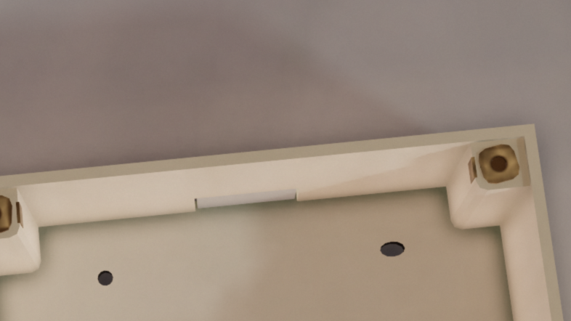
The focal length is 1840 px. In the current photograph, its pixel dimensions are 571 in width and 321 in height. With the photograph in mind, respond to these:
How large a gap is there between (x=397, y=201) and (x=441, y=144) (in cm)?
3.4

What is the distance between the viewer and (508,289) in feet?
1.23

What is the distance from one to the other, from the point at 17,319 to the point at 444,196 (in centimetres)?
9.1

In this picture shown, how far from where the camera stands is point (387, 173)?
363mm

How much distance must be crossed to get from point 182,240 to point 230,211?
11 mm

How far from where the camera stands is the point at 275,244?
1.228 ft

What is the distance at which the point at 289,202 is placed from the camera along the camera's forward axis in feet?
1.24

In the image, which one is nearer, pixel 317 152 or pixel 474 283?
pixel 317 152

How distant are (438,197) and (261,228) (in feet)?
0.12

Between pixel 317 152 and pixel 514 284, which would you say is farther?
pixel 514 284

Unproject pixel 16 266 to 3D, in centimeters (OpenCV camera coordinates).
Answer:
(-5.3, 2.1, 36.4)

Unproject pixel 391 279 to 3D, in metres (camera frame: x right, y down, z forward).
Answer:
(0.021, 0.024, 0.373)

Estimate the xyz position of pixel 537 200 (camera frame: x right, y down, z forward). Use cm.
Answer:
(4.7, 0.7, 34.4)

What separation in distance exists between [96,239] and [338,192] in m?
0.05

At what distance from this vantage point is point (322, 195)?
375 millimetres

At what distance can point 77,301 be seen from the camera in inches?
14.56

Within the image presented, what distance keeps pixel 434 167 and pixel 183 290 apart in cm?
5.7

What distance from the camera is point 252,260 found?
0.37 meters

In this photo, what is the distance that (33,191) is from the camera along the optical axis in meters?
0.35

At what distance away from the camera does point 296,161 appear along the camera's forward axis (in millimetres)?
347

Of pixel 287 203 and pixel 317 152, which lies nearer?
pixel 317 152
